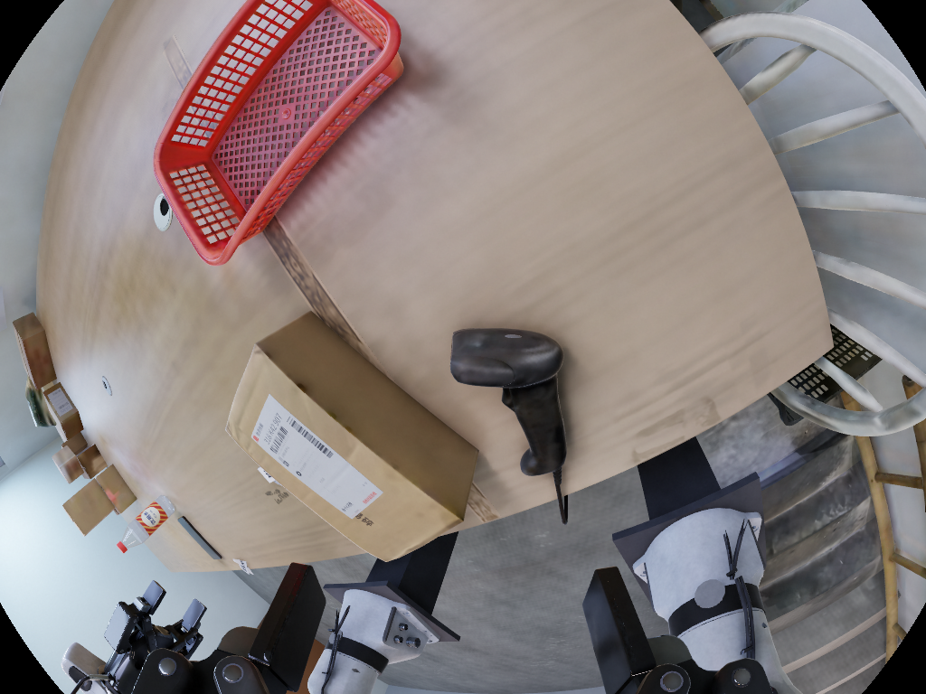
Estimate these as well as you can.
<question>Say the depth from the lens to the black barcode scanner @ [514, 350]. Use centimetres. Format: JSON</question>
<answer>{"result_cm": 27.3}</answer>
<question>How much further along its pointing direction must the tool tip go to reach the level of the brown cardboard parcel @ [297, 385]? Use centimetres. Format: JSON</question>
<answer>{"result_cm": 17.9}</answer>
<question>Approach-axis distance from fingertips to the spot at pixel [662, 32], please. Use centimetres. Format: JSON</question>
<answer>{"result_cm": 17.6}</answer>
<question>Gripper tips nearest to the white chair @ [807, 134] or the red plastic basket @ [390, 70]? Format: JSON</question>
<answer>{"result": "red plastic basket"}</answer>
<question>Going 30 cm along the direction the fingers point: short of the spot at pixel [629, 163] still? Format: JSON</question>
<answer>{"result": false}</answer>
